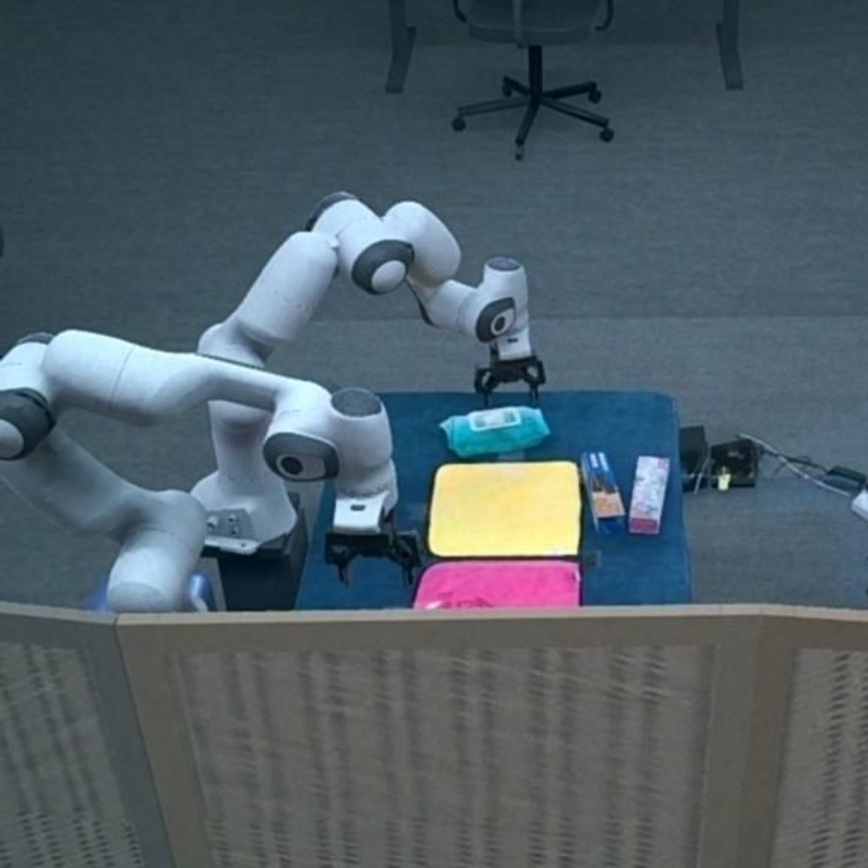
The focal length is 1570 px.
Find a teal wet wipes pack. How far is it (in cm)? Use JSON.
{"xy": [520, 421], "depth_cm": 320.3}
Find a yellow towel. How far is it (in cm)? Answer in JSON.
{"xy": [478, 528], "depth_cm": 299.1}
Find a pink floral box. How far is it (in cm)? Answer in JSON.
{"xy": [654, 473], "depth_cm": 307.0}
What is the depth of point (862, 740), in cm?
146.1
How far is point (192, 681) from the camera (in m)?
1.424
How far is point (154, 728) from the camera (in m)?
1.450
